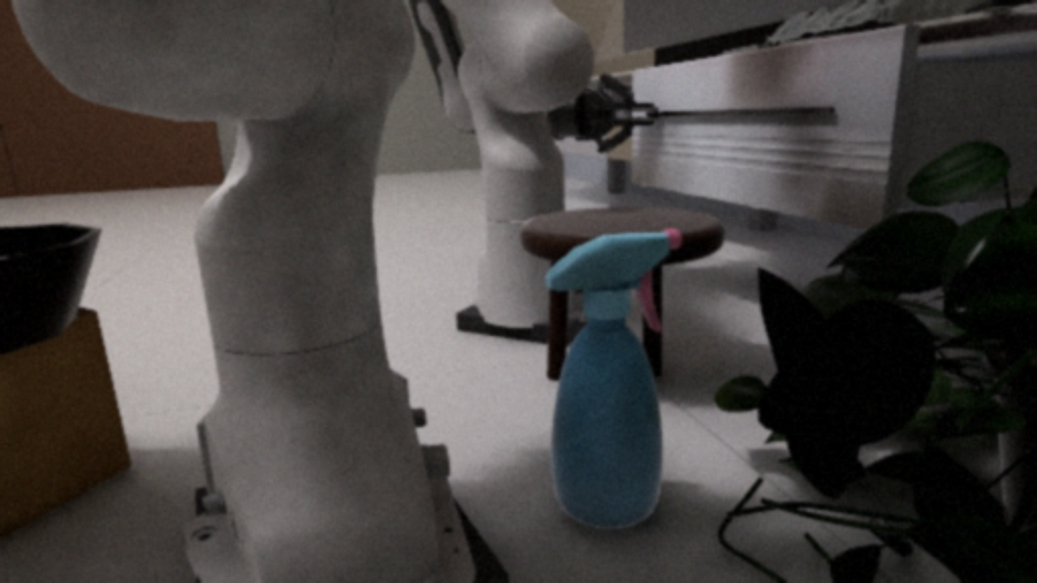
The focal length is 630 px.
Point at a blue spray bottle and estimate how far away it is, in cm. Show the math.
Pixel: (626, 452)
Edge pixels: (606, 319), (606, 528)
Span in the image = 528 − 319 = 209 px
Physical span ≈ 15.2 cm
Distance from the camera = focal length × physical span / span in the image = 630 × 15.2 / 209 = 45.8 cm
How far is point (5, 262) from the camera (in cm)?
40.7
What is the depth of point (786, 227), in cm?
158.5
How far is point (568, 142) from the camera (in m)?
2.02
